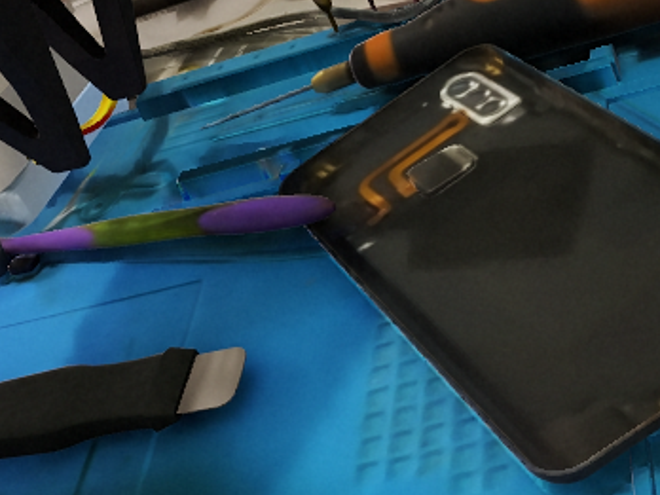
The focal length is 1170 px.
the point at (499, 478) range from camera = 25 centimetres
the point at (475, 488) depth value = 26 centimetres
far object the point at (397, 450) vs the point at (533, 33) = the point at (533, 33)
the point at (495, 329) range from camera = 28 centimetres
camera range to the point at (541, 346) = 27 centimetres
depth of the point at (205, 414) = 31 centimetres
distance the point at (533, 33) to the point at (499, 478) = 16 centimetres
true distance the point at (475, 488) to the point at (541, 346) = 4 centimetres
